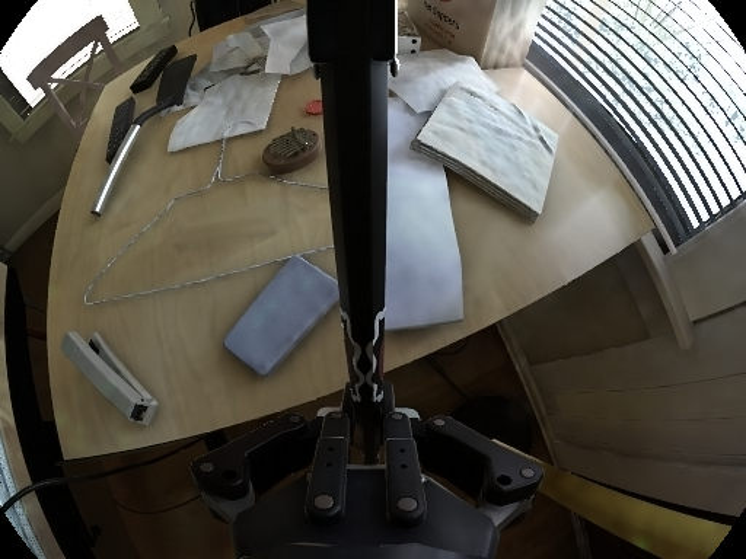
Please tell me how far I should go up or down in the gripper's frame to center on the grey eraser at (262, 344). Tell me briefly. A correction of 0.7 centimetres up.
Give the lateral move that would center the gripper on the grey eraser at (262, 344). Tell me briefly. Approximately 9.1 centimetres to the left.
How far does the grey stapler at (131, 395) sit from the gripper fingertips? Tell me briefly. It measures 24.0 centimetres.
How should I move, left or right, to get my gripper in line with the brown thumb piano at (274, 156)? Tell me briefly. Easy: left.
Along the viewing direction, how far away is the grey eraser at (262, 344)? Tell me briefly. Around 24.1 centimetres.
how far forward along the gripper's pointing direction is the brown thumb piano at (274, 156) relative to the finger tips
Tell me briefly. Approx. 16.1 centimetres.
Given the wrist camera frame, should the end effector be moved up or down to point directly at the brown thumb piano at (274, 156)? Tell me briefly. Looks like up.
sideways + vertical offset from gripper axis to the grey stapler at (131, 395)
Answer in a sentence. The gripper should go 23.3 centimetres to the left and 4.7 centimetres down.
